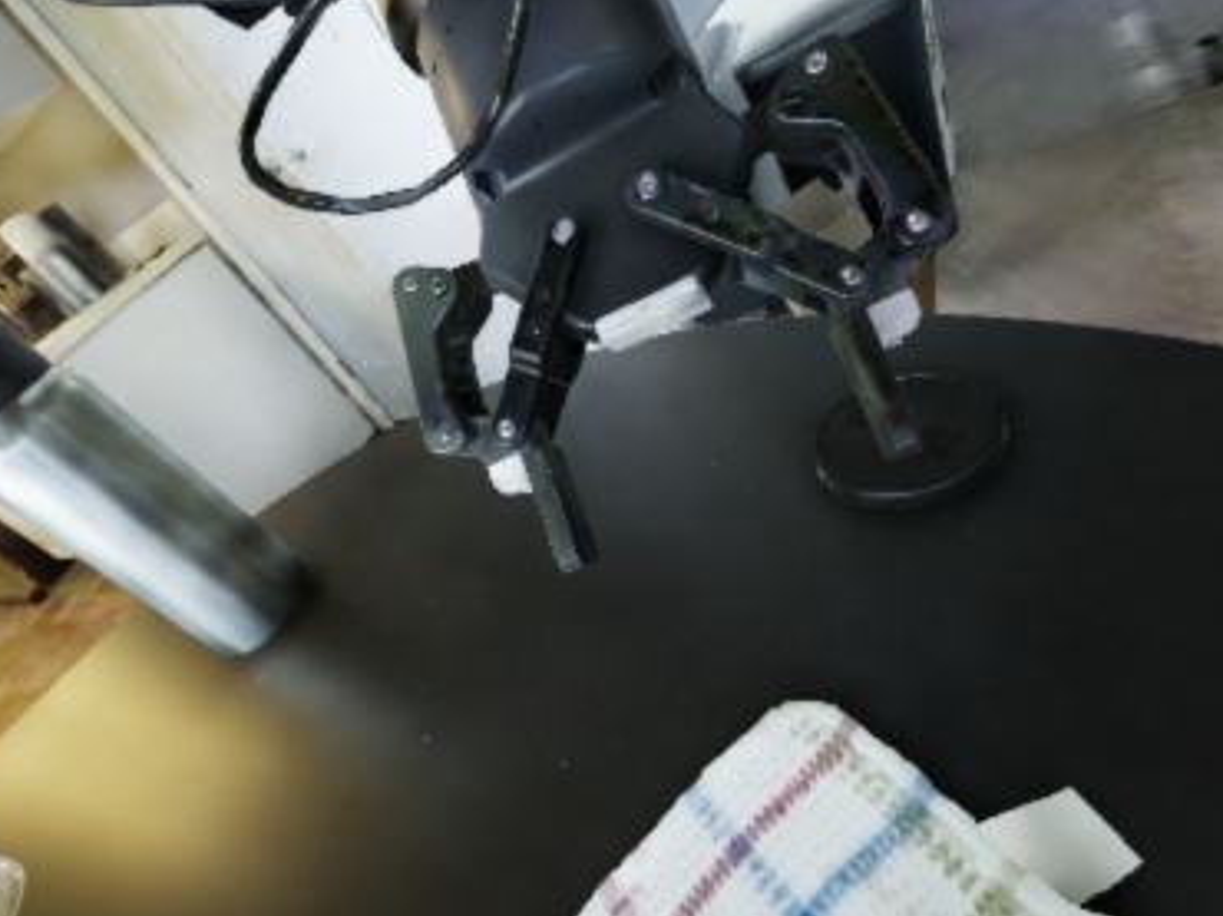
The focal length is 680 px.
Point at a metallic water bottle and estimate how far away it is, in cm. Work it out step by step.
Location: (216, 567)
Edges: (96, 569), (176, 453)
Apparent span = √((176 − 96)² + (569 − 453)²) = 141 px
Physical span ≈ 8.5 cm
Distance from the camera = focal length × physical span / apparent span = 680 × 8.5 / 141 = 41.0 cm
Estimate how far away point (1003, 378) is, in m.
0.313
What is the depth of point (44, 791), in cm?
50.0
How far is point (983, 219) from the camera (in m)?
1.636
